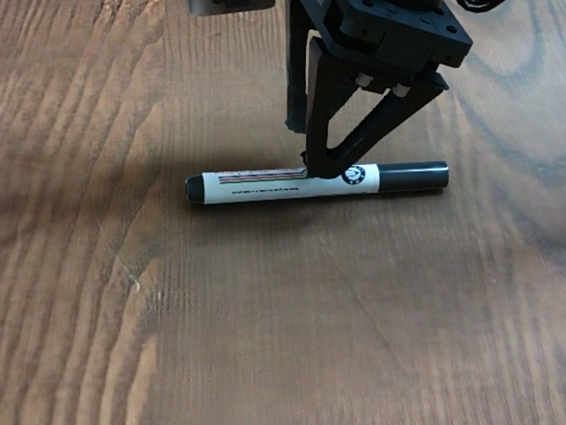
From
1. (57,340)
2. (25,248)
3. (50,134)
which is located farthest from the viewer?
(50,134)

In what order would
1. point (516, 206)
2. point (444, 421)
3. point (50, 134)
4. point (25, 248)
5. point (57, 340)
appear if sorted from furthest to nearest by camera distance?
point (50, 134) → point (516, 206) → point (25, 248) → point (57, 340) → point (444, 421)

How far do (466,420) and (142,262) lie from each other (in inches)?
7.19

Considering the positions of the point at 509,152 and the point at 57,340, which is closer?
the point at 57,340

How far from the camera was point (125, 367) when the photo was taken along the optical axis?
1.856ft

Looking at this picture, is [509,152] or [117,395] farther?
[509,152]

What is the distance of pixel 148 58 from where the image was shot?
2.693 ft

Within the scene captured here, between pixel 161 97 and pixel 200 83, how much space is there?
1.15 inches

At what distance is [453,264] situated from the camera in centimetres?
64.1

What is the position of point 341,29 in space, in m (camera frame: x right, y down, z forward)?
(0.026, -0.083, 0.587)

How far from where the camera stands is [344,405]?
55.0 centimetres

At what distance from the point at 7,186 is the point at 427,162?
0.739 ft

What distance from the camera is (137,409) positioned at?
0.54m

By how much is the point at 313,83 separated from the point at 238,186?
83 mm

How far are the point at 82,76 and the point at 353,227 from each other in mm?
227

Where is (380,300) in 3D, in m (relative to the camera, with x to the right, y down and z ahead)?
(0.046, 0.042, 0.613)

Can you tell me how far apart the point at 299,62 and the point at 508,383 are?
8.13 inches

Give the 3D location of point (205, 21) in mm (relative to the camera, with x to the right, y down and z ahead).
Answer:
(-52, -129, 870)

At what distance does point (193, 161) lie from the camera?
71.5 centimetres

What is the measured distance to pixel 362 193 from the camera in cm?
69.0

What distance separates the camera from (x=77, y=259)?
0.63m

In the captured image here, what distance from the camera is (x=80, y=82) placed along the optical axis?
79.0cm

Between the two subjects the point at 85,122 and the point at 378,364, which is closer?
the point at 378,364
